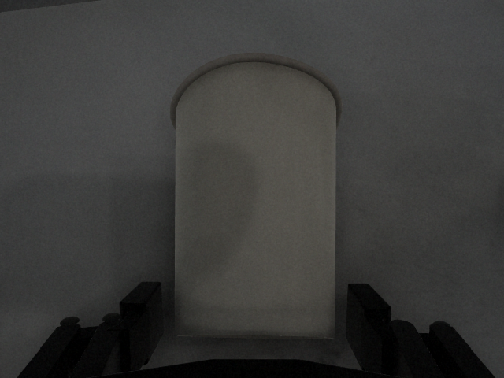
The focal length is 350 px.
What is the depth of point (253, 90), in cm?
11.0
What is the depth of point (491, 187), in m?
0.190
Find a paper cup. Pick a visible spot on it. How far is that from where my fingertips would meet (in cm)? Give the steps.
Where the fingertips would meet: pixel (253, 309), depth ≈ 11.7 cm
Paper cup: pixel (239, 191), depth ≈ 10.1 cm
Ahead = object depth - fingertip depth = 10.1 - 11.7 = -1.6 cm
Right of the fingertips ≈ -0.4 cm
Down from the fingertips ≈ -3.9 cm
Straight-line distance = sqrt(ahead^2 + right^2 + down^2) = sqrt((-1.6)^2 + (-0.4)^2 + (-3.9)^2) = 4.2 cm
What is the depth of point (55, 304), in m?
0.134
